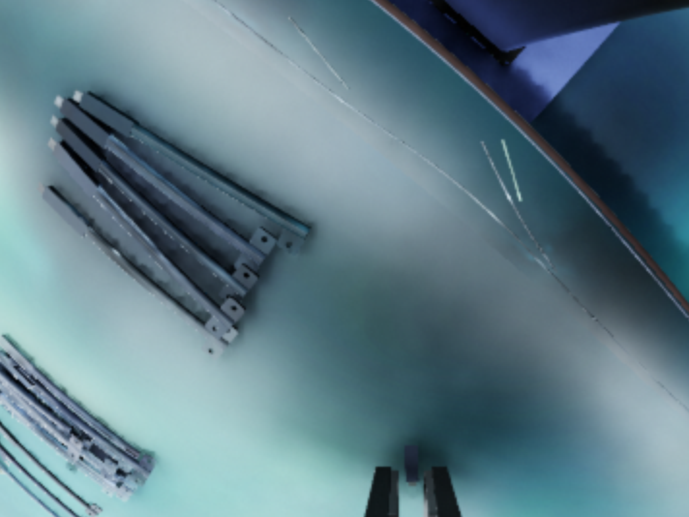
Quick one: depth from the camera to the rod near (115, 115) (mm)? 130 millimetres
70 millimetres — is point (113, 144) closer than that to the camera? No
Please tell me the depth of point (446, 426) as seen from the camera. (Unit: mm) 167 millimetres
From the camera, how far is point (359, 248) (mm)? 142 millimetres
